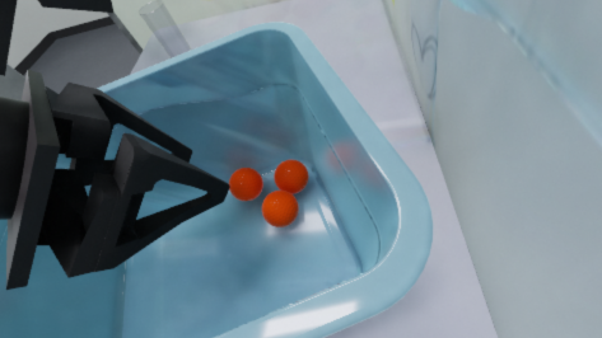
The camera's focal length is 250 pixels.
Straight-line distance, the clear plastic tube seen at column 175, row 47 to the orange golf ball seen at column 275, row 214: 40 cm.
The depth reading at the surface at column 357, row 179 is 16 cm.
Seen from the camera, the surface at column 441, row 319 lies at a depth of 23 cm.
